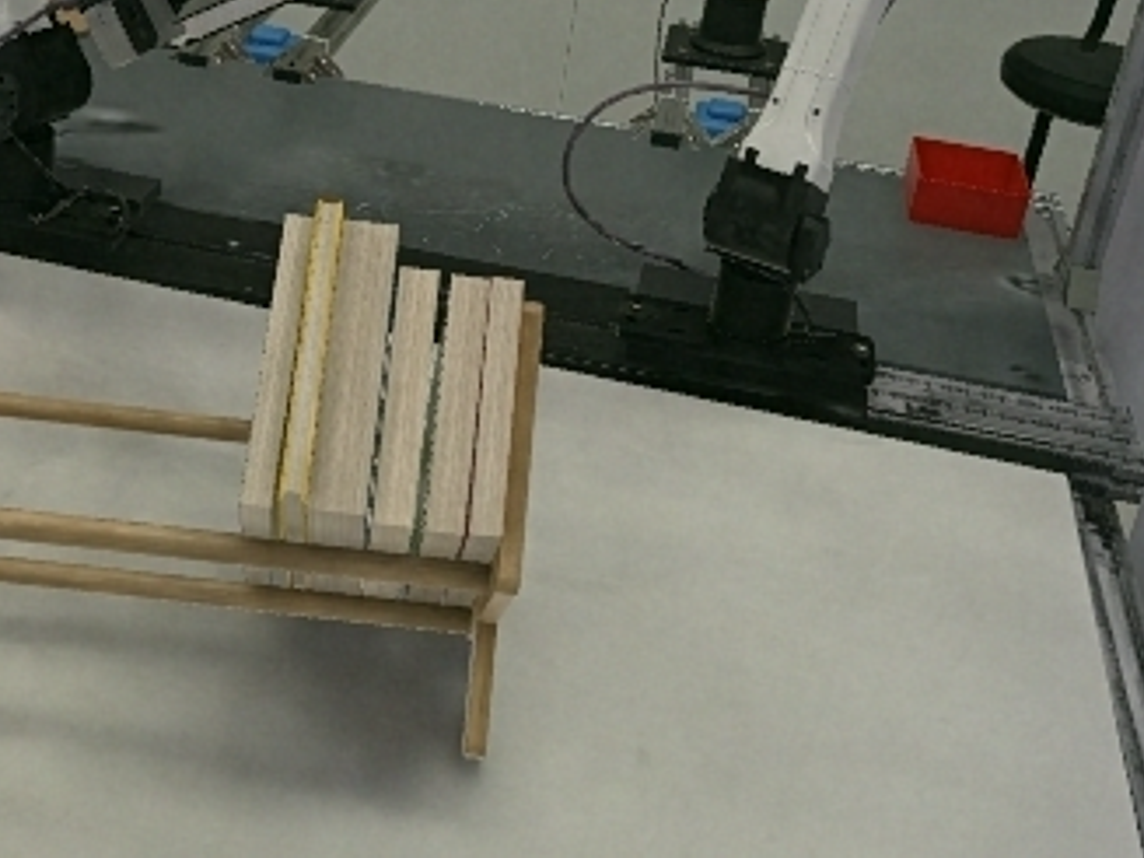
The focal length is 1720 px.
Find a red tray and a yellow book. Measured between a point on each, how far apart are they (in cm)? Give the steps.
Red tray: pixel (981, 194), depth: about 163.0 cm
Yellow book: pixel (316, 348), depth: about 80.8 cm
Gap in the image plane: about 59.6 cm
Depth gap = 163.0 - 80.8 = 82.2 cm
Straight-line distance = sqrt(gap in the image plane^2 + depth gap^2) = sqrt(59.6^2 + 82.2^2) = 101.5 cm
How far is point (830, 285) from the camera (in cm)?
150.8
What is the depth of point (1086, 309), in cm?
152.6
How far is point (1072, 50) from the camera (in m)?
2.646
